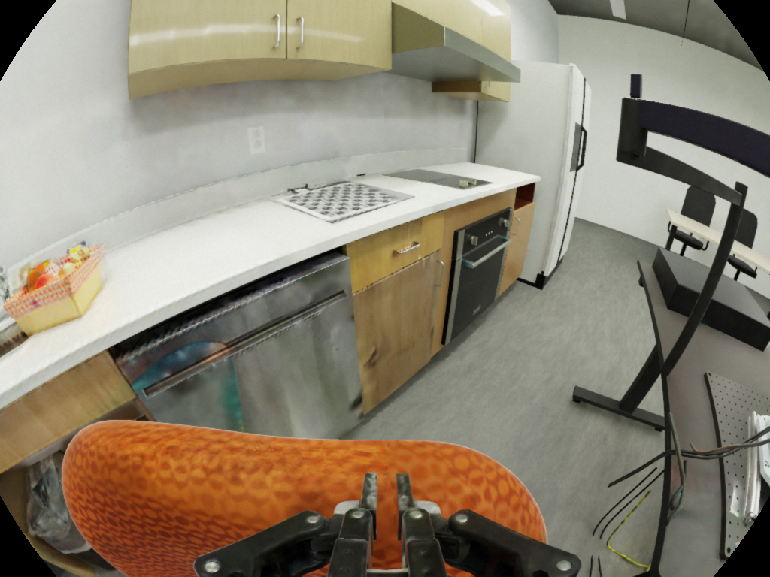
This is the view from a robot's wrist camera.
1. how far do the fingers have to go forward to get to the surface at (471, 502)
Measure in centimetres. Leave out the unit.
1.1
2. Is the target, the surface at (317, 457), left or right of where the fingers are?
left
3. am i left of the surface at (471, 502)
Answer yes or no.
Yes.
4. What's the z-distance of the surface at (317, 457) from the camera (centimetres)? Leave out the unit.
17.4
5. Is the surface at (182, 560) to your left, gripper-wise? Answer yes or no.
Yes.
6. What is the projected distance from the fingertips to the surface at (182, 560) along the approach direction (centimetres)? Leave out the unit.
1.9
